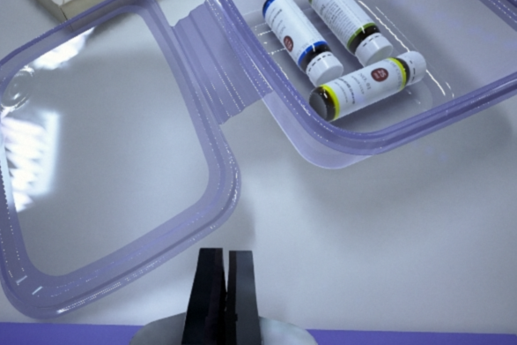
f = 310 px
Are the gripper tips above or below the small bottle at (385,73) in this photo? The gripper tips appear below the small bottle at (385,73) in the photo.
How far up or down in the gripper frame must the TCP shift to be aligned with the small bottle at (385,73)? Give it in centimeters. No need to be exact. Nudge it 6 cm up.
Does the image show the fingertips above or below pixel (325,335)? The fingertips appear above pixel (325,335) in the image.
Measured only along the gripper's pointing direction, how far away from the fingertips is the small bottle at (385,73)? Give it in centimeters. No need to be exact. Roughly 12 cm ahead of the tips.
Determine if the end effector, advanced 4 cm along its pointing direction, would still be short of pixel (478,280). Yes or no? yes
